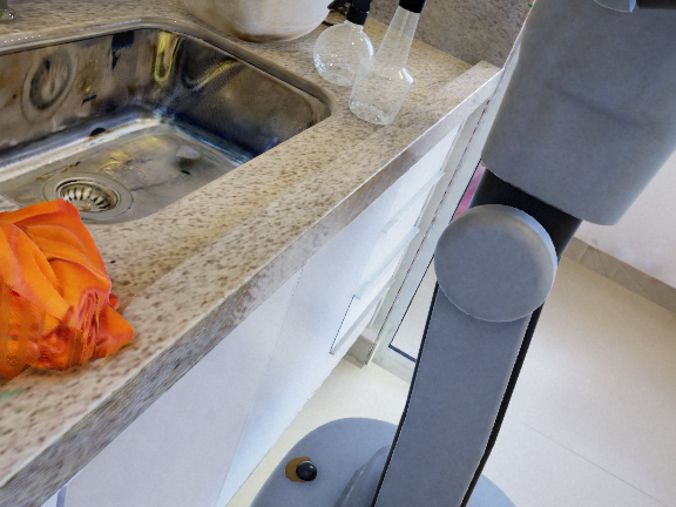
farther from viewpoint the round clear spray bottle @ x=336, y=60 vs the orange cloth @ x=28, y=283: round clear spray bottle
depth margin the cabinet drawer @ x=378, y=284 over the steel sink @ x=45, y=88 (centimetres): 62.9
the surface at x=144, y=194 depth from viewpoint (centimetres): 99.1
camera range to the surface at x=283, y=317 (centimetres): 88.2
distance from the cabinet drawer @ x=378, y=284 to the orange cloth @ x=28, y=283 (centimetres): 118.6
the steel sink @ x=45, y=88 ↔ the surface at x=7, y=254 distance (centimetres): 60.4
3D dist the surface at x=317, y=92 to the round clear spray bottle @ x=336, y=60 (centimetres): 5.6
depth reading for the surface at x=317, y=92 (centimetres): 104.0
